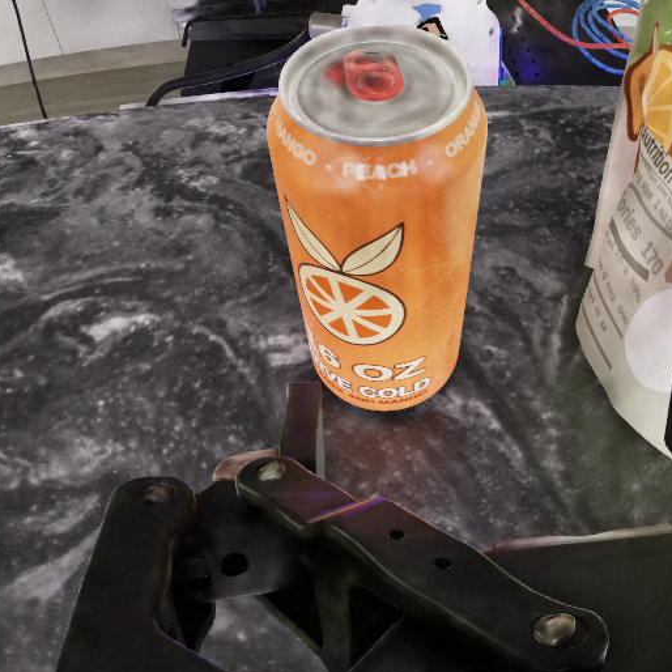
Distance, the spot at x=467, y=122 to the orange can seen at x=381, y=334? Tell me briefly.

I'd say 8.4 cm.

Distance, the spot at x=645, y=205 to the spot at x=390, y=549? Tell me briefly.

I'd say 20.1 cm.

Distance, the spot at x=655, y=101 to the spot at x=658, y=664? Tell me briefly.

I'd say 21.0 cm.

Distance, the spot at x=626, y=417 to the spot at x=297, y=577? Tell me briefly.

I'd say 21.7 cm.

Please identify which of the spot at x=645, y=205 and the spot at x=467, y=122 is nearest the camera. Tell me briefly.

The spot at x=467, y=122, by the look of it.

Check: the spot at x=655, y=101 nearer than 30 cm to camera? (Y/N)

Y

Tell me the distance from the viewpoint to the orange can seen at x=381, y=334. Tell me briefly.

It's roughly 23.7 cm from the lens.

